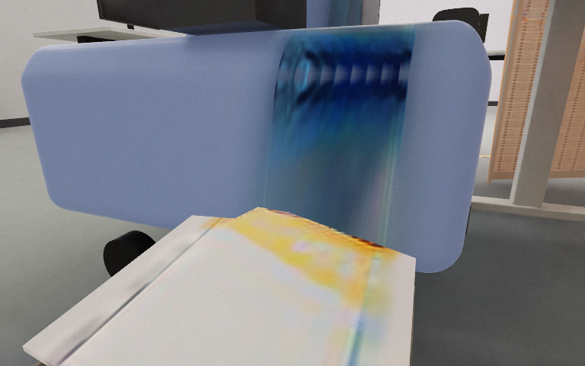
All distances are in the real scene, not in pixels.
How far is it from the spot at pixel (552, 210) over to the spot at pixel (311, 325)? 1147 millimetres
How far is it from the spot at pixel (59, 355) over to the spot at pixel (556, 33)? 1234 millimetres
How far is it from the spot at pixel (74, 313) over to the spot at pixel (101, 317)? 25 millimetres
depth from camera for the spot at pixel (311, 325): The depth is 194 millimetres.
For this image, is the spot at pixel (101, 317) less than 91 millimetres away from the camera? no
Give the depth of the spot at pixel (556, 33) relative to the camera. Approximately 900 millimetres.
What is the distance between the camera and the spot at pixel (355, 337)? 182 millimetres from the camera.
